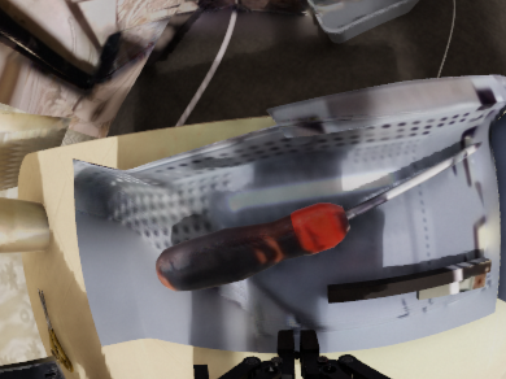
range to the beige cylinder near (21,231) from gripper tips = 0.30 meters
